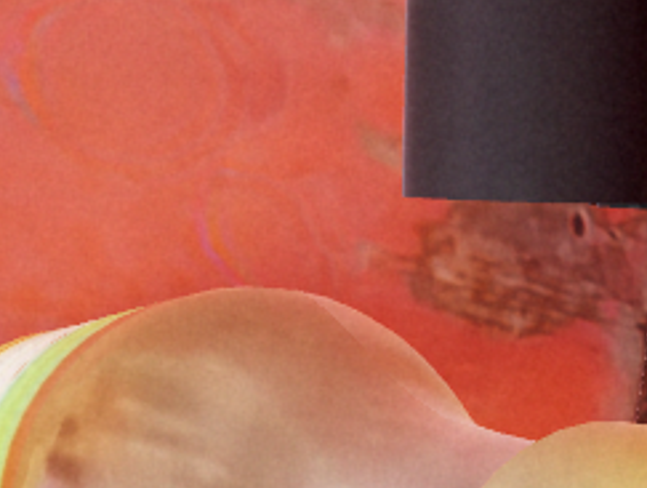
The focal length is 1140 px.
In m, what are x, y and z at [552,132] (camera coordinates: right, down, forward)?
(0.009, -0.004, 0.044)

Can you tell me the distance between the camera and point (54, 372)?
6.96 inches

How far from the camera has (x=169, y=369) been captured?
0.147m

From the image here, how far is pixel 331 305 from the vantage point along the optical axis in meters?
0.162

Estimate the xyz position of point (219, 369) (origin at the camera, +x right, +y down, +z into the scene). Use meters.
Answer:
(-0.013, 0.015, 0.143)

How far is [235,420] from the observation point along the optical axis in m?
0.135

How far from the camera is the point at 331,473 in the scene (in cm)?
12.0

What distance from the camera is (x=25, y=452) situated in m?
0.164

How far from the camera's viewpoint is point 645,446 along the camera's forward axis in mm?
85

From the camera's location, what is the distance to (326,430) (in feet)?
0.414

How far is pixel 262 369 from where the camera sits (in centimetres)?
14.0

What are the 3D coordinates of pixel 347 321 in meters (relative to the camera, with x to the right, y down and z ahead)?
(0.003, 0.010, 0.155)
